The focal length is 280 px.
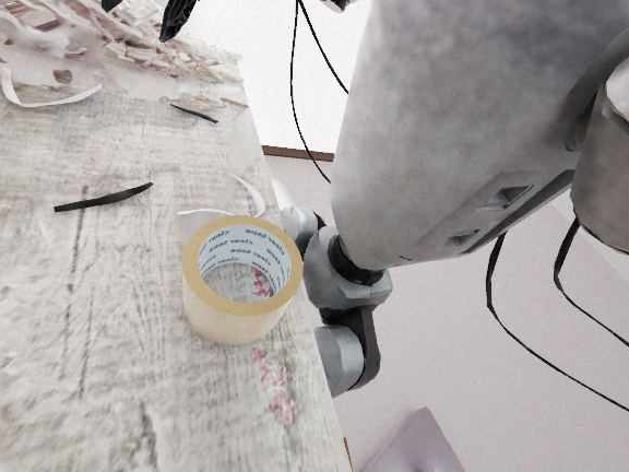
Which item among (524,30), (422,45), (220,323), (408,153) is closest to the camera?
(524,30)

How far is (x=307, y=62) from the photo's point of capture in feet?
4.49

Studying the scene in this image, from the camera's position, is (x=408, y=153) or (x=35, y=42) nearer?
(x=408, y=153)

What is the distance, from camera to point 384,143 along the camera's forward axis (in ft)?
0.72

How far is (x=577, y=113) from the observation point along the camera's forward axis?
0.438 feet

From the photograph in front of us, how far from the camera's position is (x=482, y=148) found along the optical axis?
0.16 metres

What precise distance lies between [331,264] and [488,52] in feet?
1.01

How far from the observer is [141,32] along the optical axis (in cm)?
48.3

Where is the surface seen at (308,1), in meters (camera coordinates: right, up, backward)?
(-0.023, 0.966, -1.174)

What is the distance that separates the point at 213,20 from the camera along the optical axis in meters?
1.14

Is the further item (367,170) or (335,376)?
(335,376)

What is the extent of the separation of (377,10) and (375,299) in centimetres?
33.1

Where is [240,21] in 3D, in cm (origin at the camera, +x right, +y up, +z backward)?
(-30.0, 87.9, -116.6)

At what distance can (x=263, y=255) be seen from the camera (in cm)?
32.8

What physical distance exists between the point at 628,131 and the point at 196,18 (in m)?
1.43

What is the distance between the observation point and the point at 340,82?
19.46 inches

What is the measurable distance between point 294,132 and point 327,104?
242 millimetres
